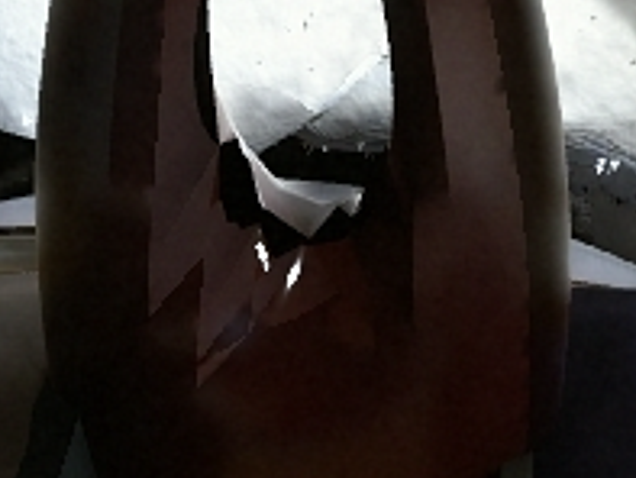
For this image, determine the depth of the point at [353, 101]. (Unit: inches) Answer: I'd estimate 8 inches.
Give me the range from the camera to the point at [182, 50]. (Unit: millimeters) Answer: Around 63 millimeters.
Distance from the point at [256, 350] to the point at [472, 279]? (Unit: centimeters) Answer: Estimated: 1 centimeter.
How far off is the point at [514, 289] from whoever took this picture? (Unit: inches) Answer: Approximately 3 inches.
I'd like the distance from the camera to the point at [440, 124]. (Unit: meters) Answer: Roughly 0.06 meters from the viewpoint.
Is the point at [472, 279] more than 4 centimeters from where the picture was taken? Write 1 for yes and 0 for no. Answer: 1
